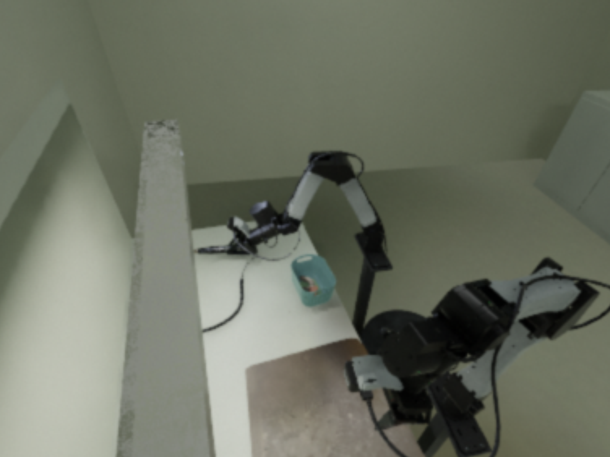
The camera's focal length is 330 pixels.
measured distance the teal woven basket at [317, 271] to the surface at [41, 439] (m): 0.8
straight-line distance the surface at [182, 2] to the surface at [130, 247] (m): 1.9
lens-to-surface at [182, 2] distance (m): 2.4
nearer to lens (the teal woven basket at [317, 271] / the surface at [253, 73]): teal woven basket at [317, 271]
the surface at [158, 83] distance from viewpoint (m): 2.6
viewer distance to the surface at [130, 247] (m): 1.3
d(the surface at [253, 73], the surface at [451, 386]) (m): 2.6
